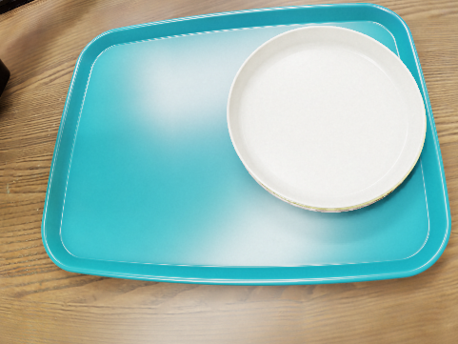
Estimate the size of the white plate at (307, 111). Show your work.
Actual span: about 18.6 cm
Opposite edges: (226, 117), (424, 117)
Span in pixels = 424 - 226 = 198 px
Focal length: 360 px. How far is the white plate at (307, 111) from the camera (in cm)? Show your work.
Depth = focal length * actual span / span in pixels = 360 * 18.6 / 198 = 33.8 cm
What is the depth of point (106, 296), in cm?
31.4
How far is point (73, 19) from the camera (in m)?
0.48
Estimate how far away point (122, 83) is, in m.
0.41
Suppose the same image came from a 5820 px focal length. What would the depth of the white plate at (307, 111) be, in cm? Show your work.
Depth = focal length * actual span / span in pixels = 5820 * 18.6 / 198 = 546.7 cm
